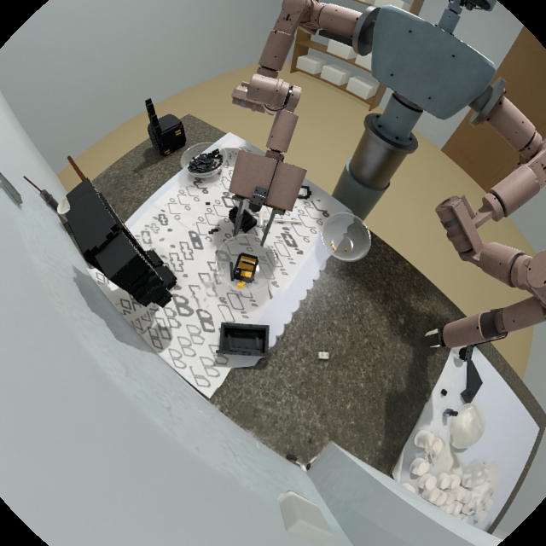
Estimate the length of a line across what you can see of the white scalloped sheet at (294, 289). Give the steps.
True size ≈ 6.3 cm
Edge pixels: (285, 283), (306, 297)
Size in the image = √((306 - 285)² + (297 - 283)²) = 25 px
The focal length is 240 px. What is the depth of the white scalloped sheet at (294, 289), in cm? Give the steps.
Depth = focal length × true size / size in the image = 240 × 6.3 / 25 = 60.5 cm
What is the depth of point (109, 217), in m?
0.312
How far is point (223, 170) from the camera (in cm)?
74.6
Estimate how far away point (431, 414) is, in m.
0.520
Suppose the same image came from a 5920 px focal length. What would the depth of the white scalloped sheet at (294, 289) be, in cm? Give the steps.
Depth = focal length × true size / size in the image = 5920 × 6.3 / 25 = 1491.8 cm
